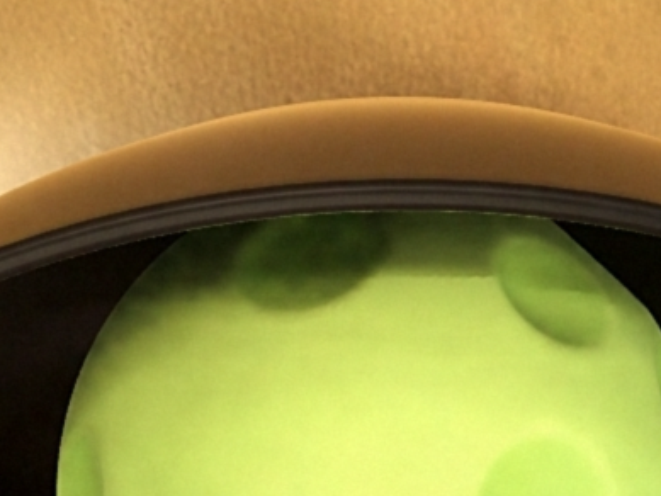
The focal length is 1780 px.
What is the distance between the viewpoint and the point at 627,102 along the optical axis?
19.9cm

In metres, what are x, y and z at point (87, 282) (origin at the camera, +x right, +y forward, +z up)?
(-0.028, 0.201, -0.004)

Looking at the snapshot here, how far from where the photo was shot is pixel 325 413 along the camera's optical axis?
0.151 metres

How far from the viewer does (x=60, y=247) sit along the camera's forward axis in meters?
0.133

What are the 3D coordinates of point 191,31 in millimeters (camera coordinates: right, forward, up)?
(-15, 195, 24)

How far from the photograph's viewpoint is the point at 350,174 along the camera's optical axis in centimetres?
13.2

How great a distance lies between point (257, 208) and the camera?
0.430 feet

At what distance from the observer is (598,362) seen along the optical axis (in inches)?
6.26

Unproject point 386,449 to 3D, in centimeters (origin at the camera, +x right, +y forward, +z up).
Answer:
(0.5, 15.0, -1.7)

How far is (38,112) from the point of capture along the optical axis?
0.200 meters

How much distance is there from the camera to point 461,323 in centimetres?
15.5

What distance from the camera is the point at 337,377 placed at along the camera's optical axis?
0.152 meters
